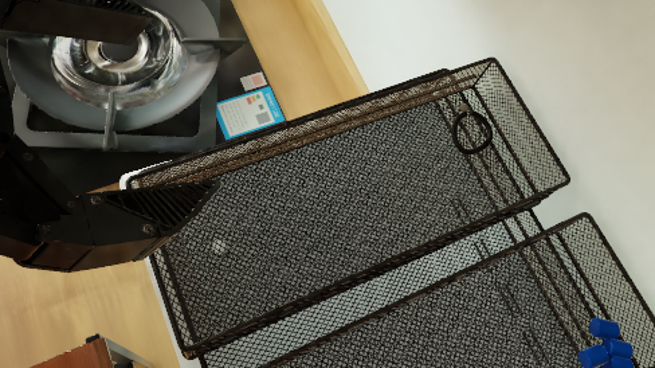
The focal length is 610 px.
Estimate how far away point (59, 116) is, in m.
0.672
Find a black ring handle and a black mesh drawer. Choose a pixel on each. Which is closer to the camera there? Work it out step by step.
Black ring handle: at (459, 118), depth ~ 50.0 cm
Black mesh drawer: at (318, 241), depth ~ 43.8 cm
Compare the depths: 43.8 < 50.0
Closer to the camera: black mesh drawer
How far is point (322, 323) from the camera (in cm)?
46.0
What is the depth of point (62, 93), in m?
0.700
